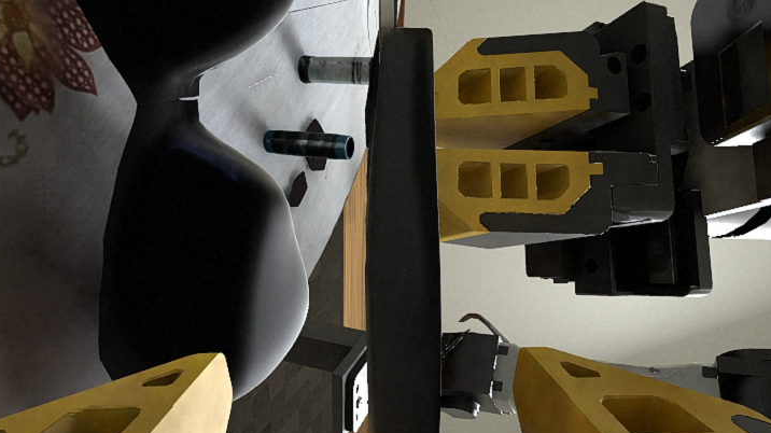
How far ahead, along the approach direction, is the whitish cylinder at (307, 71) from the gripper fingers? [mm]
272mm.
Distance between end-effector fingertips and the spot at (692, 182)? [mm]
127mm.
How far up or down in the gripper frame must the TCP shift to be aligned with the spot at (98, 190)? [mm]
13mm down.
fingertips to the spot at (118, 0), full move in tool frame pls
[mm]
84mm to the left; 58mm up; 114mm forward.
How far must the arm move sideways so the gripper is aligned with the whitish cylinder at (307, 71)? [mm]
42mm to the left.
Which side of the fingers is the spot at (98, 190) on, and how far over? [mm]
113mm to the left.
